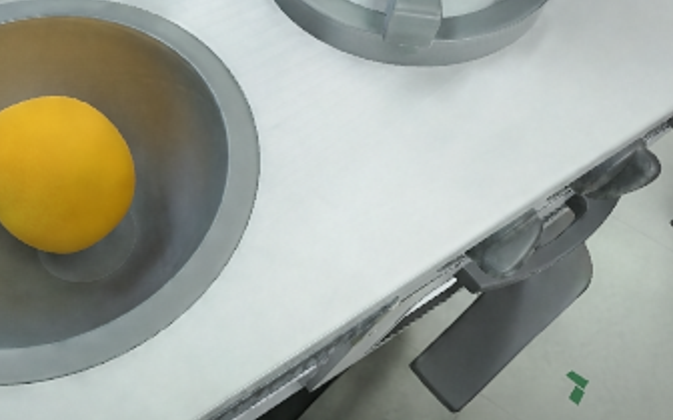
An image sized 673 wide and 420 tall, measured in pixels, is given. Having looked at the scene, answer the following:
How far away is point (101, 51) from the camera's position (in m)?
0.203

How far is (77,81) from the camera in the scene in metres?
0.209

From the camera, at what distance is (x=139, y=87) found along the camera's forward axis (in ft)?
0.695

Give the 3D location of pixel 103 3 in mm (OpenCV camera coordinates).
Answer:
(-105, -85, 198)

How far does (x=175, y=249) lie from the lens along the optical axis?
0.197 m

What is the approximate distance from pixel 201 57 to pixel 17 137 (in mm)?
78

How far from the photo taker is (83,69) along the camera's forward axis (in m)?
0.207

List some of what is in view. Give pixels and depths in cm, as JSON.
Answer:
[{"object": "yellow ball", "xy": [45, 179], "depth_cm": 15.8}]

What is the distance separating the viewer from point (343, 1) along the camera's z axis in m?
0.207

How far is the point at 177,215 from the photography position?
0.682 ft

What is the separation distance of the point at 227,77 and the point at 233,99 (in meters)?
0.011

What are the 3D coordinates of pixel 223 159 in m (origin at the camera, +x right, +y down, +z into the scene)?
(-0.051, -0.018, 0.186)

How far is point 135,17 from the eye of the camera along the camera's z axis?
0.197 metres
